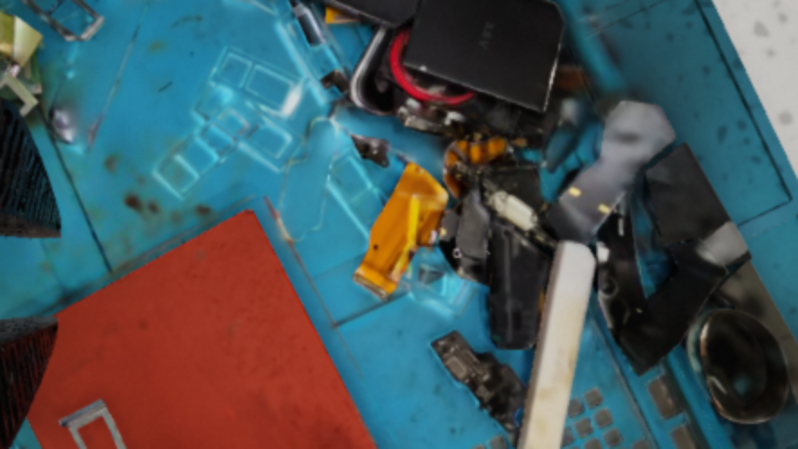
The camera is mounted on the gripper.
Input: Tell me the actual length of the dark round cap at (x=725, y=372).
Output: 4.2 cm
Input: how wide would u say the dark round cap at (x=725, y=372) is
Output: 2.9 cm
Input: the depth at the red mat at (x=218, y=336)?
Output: 23.5 cm
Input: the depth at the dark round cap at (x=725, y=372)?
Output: 23.9 cm
